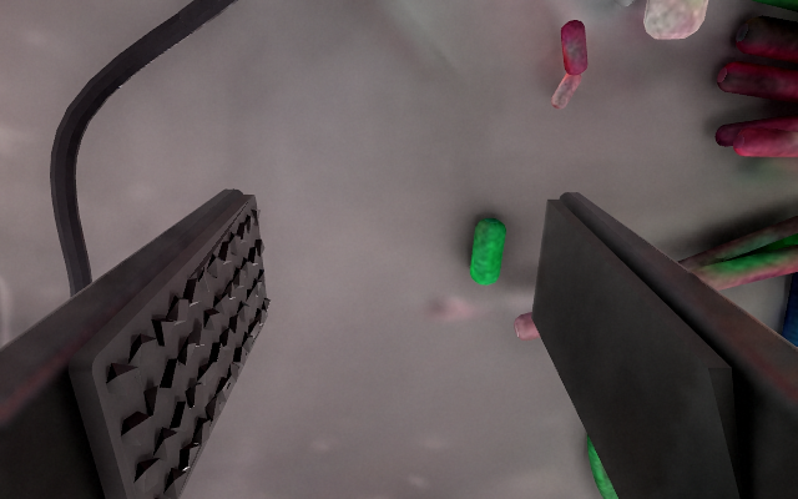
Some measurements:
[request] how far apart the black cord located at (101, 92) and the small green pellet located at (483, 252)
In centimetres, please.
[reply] Approx. 10.3 centimetres
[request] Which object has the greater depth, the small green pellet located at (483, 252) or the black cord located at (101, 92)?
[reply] The small green pellet
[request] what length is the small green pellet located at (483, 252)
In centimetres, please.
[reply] Approx. 2.1 centimetres
